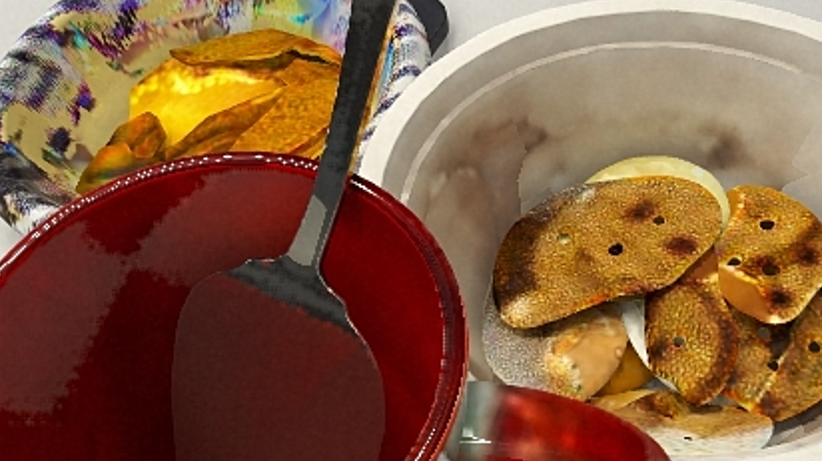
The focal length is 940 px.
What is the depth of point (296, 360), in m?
0.176
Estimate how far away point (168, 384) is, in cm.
21.0
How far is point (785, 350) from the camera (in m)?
0.251
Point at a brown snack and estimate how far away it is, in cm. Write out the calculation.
Position in the image: (605, 220)
Endpoints: (492, 274), (719, 206)
Span in pixels = sqrt((719 - 492)**2 + (274 - 206)**2) = 237 px
Real span ~ 6.7 cm
Distance from the camera = focal length * real span / span in pixels = 940 * 6.7 / 237 = 26.6 cm
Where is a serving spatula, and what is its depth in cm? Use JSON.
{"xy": [278, 400], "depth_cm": 18.2}
